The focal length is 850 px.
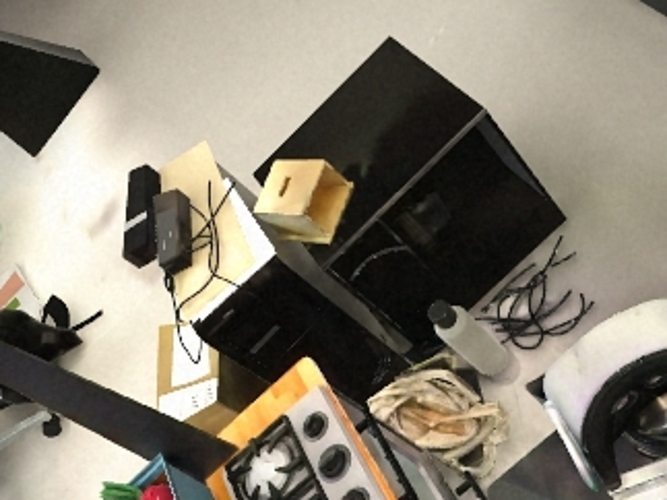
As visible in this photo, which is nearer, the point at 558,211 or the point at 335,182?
the point at 335,182

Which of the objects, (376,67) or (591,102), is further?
(591,102)

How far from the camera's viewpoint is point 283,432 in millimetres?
1339

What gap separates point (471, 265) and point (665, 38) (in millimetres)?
746

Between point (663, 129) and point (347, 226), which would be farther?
point (663, 129)

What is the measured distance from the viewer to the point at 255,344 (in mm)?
1759

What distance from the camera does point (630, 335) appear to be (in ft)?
2.610

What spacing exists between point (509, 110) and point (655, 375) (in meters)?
1.581

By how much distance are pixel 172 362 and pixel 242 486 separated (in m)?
0.899

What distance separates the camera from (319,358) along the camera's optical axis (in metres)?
1.870

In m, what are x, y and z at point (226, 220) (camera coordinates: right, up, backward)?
(-0.231, 0.063, -1.833)

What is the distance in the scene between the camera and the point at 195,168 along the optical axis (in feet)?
6.600

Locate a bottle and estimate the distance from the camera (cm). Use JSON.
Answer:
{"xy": [449, 327], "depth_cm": 174.8}

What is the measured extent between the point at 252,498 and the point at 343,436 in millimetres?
174

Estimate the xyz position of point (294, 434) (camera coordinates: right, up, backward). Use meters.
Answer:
(-0.063, -0.294, -1.340)

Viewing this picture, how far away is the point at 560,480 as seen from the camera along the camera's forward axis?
92.1cm

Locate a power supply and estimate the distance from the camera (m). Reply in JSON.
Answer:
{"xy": [168, 259], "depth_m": 1.803}

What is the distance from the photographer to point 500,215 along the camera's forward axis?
1973 mm

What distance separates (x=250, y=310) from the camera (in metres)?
1.708
